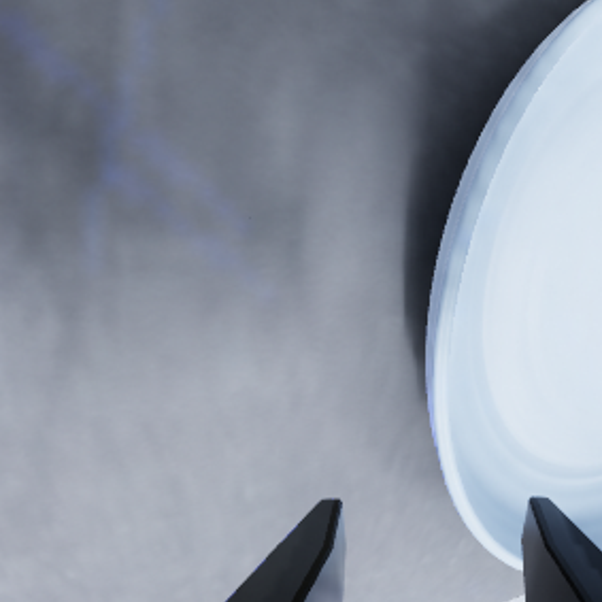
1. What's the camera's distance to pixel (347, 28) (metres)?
Approx. 0.114 m
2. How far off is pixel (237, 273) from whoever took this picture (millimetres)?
Approx. 125 mm
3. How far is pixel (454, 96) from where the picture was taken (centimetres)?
Approx. 12.6 cm
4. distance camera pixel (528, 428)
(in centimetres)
Approx. 16.4 cm
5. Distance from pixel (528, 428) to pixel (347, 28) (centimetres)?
Approx. 12.1 cm
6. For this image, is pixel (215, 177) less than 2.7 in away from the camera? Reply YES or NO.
NO
